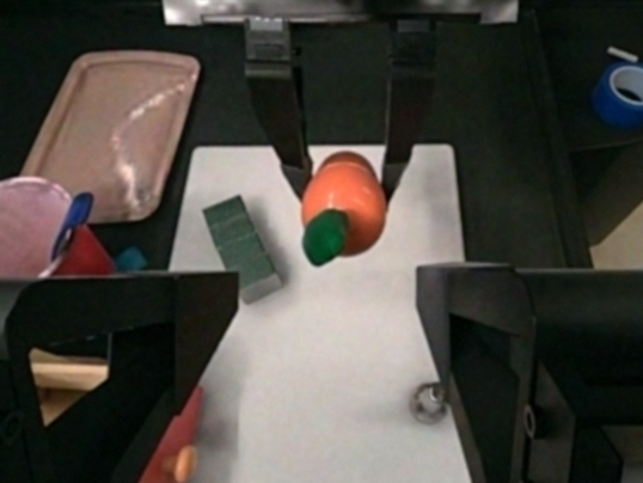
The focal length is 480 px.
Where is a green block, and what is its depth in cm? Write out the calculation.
Location: (245, 225)
Edge pixels: (212, 240), (253, 223)
Span in pixels = √((253 - 212)² + (240 - 223)²) = 44 px
Actual span ≈ 3.7 cm
Depth = focal length · actual span / span in pixels = 480 · 3.7 / 44 = 40.4 cm
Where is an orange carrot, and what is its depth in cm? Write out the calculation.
Location: (354, 200)
Edge pixels: (301, 217), (383, 193)
Span in pixels = √((383 - 301)² + (217 - 193)²) = 85 px
Actual span ≈ 3.8 cm
Depth = focal length · actual span / span in pixels = 480 · 3.8 / 85 = 21.5 cm
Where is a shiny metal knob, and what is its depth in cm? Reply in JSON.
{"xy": [422, 405], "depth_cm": 36.7}
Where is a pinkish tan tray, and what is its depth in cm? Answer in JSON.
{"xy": [97, 111], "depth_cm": 54.0}
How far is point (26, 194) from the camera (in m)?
0.37
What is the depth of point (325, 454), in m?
0.37
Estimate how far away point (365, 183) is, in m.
0.21
